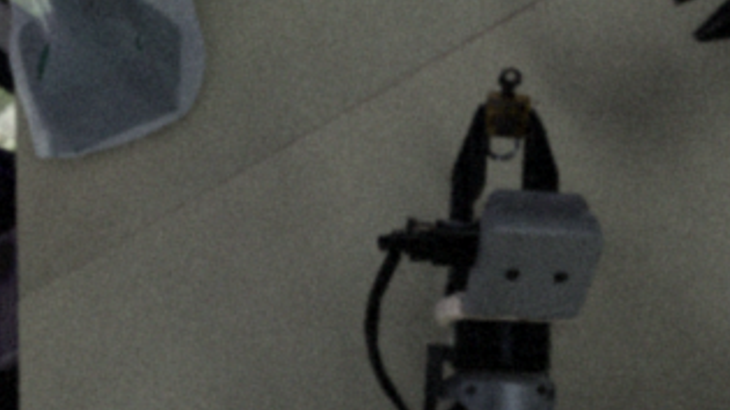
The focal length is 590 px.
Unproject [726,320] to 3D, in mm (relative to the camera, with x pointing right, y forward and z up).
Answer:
(235, 335, -76)

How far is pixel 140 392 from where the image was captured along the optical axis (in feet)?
1.748

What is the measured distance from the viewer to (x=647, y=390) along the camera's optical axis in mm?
344

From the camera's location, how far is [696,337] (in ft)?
1.118

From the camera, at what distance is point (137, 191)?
2.075 ft

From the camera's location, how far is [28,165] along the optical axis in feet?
2.377

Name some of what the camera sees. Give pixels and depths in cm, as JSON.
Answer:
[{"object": "brass padlock", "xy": [504, 105], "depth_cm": 31.0}]

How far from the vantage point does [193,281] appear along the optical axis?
0.554m

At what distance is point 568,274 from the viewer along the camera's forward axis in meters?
0.220

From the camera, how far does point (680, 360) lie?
13.42 inches

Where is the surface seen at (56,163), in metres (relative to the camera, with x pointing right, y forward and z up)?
(-0.301, 0.706, 0.045)
